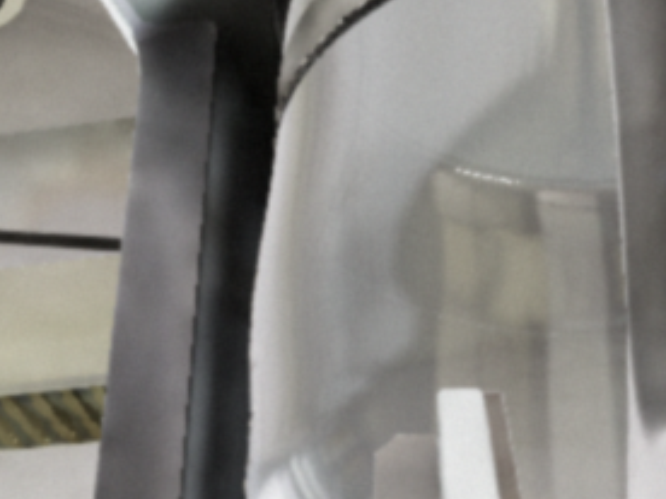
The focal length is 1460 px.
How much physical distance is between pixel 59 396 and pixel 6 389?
2.0cm

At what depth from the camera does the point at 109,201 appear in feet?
2.229

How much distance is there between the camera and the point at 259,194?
1.087 feet

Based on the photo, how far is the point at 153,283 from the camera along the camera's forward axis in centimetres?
28.6

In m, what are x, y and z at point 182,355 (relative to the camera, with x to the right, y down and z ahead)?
(-0.028, 0.020, 0.276)

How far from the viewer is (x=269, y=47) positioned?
32.5 cm

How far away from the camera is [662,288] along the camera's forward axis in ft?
0.628

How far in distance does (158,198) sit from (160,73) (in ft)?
0.104

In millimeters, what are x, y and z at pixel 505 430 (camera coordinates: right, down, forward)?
(17, 18, 146)

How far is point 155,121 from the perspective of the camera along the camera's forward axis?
30.7cm

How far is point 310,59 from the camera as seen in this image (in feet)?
0.865

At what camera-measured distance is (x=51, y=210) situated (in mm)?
686

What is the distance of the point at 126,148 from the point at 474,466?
1.870 feet

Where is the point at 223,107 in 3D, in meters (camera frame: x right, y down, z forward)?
(-0.023, -0.030, 0.315)

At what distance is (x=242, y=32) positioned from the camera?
0.320 meters
